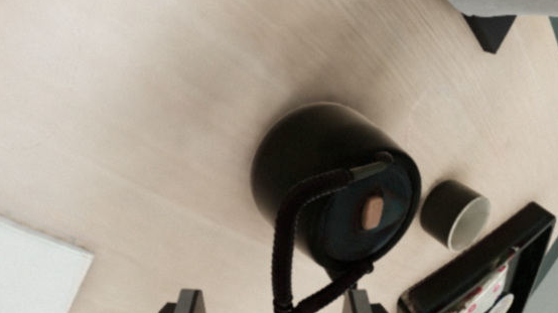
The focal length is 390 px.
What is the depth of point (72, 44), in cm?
16.8
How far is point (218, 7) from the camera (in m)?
0.19
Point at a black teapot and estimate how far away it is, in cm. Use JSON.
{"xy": [315, 154], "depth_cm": 19.5}
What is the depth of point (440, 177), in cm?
33.4
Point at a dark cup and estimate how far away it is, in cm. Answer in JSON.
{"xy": [456, 213], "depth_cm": 29.8}
